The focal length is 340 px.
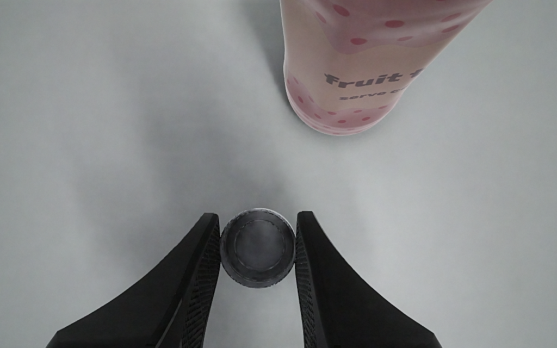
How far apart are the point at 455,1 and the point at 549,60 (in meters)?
0.193

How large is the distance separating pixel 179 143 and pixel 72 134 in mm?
71

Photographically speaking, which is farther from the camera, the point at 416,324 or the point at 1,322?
the point at 1,322

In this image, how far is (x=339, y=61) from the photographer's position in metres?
0.101

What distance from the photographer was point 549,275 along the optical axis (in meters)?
0.195

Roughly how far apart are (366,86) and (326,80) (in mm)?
15

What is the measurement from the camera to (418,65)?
10.9 centimetres

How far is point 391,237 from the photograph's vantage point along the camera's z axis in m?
0.202

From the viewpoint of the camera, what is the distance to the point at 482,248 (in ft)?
0.650

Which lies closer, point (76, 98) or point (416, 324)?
point (416, 324)

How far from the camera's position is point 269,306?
203 mm

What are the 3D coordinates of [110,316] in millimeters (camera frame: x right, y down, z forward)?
(-36, 31, 73)

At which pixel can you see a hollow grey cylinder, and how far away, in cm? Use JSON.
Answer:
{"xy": [243, 242], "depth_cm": 14.0}

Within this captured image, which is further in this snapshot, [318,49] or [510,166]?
[510,166]

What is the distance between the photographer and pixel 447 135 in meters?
0.204

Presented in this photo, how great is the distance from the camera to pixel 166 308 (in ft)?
0.250

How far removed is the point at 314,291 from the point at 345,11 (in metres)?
0.066

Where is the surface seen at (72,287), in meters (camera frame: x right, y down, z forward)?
(-0.129, 0.071, 0.211)
